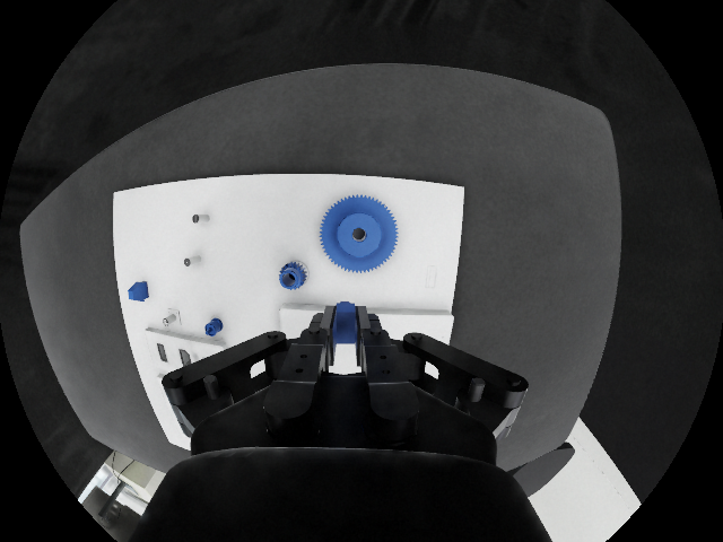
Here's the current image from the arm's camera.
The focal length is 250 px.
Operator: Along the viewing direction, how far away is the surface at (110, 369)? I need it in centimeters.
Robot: 23.9 centimetres
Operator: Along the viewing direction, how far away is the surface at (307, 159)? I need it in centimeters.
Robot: 19.8 centimetres
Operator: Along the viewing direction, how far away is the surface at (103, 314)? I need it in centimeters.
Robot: 22.0 centimetres
